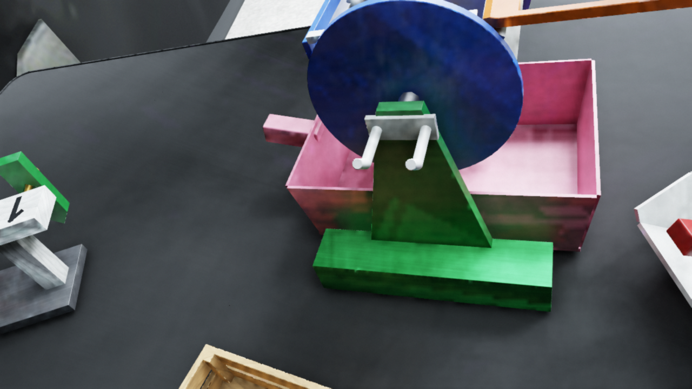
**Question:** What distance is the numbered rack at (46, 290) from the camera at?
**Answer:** 40.1 cm

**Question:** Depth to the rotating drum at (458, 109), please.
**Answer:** 26.1 cm

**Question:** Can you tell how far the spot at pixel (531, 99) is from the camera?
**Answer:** 37.9 cm

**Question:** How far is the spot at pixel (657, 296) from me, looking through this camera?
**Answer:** 29.0 cm

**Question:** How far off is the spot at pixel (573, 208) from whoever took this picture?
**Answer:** 28.5 cm

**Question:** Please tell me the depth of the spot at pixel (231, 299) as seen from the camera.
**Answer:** 36.3 cm

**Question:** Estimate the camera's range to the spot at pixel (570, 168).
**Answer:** 35.6 cm

